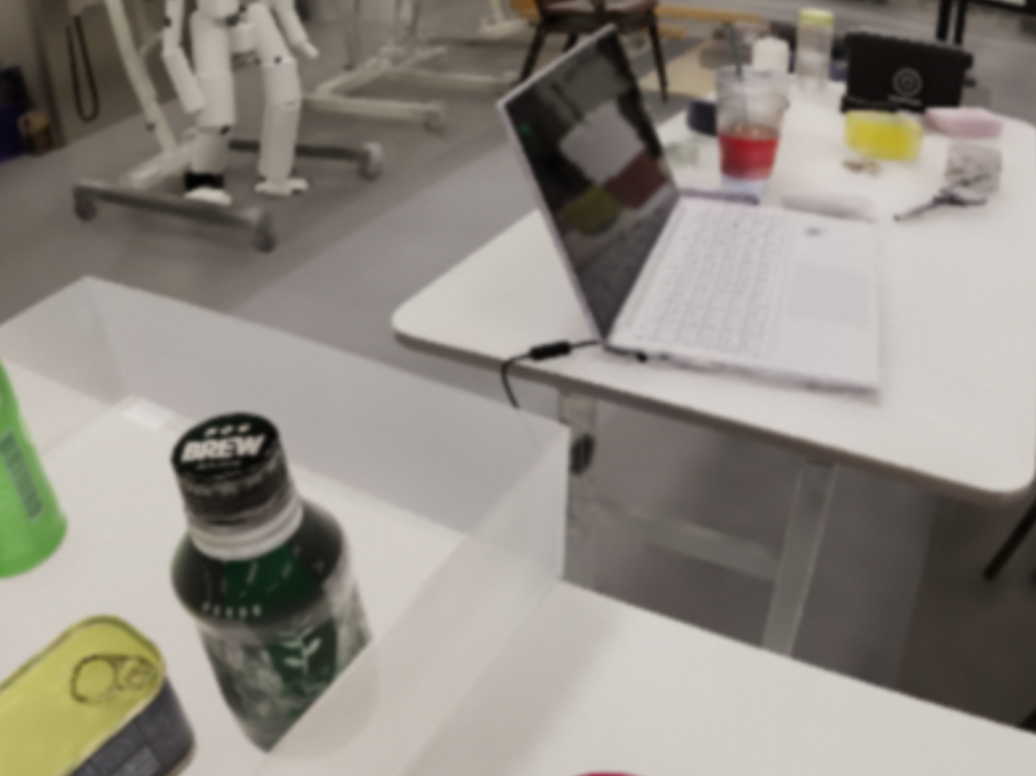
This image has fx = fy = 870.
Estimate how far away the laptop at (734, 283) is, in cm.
70.8
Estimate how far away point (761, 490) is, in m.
1.650
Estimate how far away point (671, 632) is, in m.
0.375
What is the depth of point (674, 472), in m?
1.697
